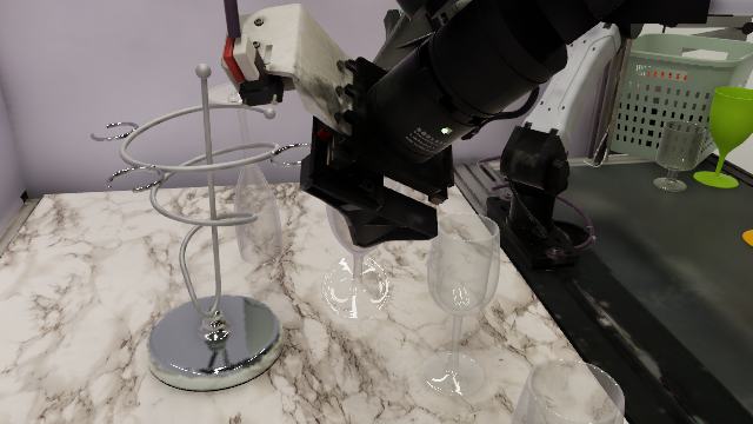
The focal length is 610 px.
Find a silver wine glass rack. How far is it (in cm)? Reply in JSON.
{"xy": [205, 328], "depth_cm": 67.5}
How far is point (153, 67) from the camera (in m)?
1.014
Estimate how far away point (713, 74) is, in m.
1.101
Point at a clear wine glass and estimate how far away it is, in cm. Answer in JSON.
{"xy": [472, 259], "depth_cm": 55.4}
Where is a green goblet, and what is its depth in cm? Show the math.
Pixel: (739, 107)
Edges: (714, 186), (739, 87)
Apparent size = √((739 − 714)² + (186 − 87)²) = 102 px
True size ≈ 18.5 cm
Depth = focal length × true size ÷ apparent size = 610 × 18.5 ÷ 102 = 110.6 cm
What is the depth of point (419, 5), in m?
0.308
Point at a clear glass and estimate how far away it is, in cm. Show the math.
Pixel: (680, 152)
Edges: (669, 190), (686, 121)
Apparent size = √((686 − 669)² + (190 − 121)²) = 71 px
True size ≈ 12.8 cm
Depth = focal length × true size ÷ apparent size = 610 × 12.8 ÷ 71 = 110.0 cm
